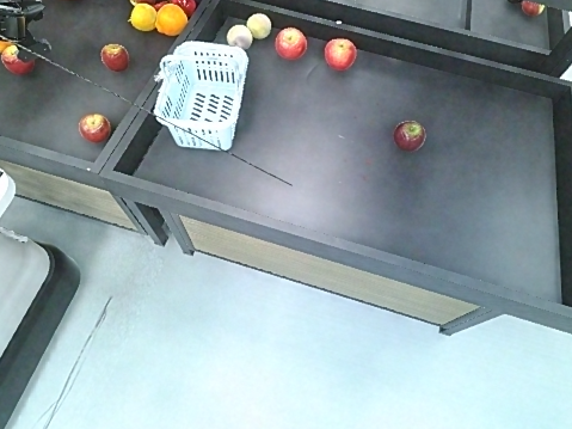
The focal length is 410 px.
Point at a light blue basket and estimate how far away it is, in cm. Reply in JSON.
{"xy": [227, 124], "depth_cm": 101.6}
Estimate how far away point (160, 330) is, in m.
1.54
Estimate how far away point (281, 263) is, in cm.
142.7
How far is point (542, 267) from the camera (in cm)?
103.5
